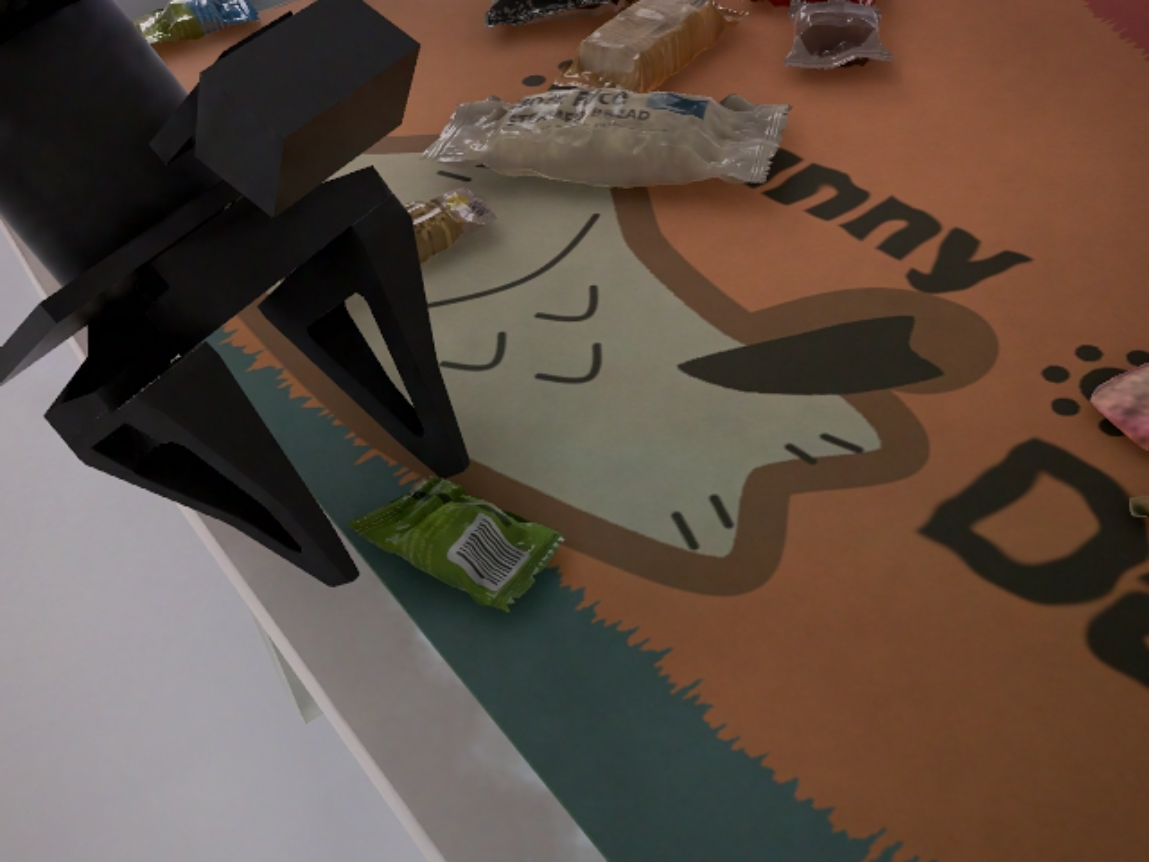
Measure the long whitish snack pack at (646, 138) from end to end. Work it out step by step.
Actual size ≈ 13.5 cm
Edge pixels: (443, 129), (778, 145)
Size in the image = √((778 - 443)² + (145 - 129)²) = 335 px
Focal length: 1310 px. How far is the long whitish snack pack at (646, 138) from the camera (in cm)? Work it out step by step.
Depth = focal length · actual size / size in the image = 1310 · 13.5 / 335 = 52.8 cm
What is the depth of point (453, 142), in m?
0.52
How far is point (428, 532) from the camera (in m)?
0.37
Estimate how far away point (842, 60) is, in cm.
54.7
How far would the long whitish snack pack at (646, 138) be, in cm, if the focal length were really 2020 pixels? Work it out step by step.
Depth = focal length · actual size / size in the image = 2020 · 13.5 / 335 = 81.4 cm
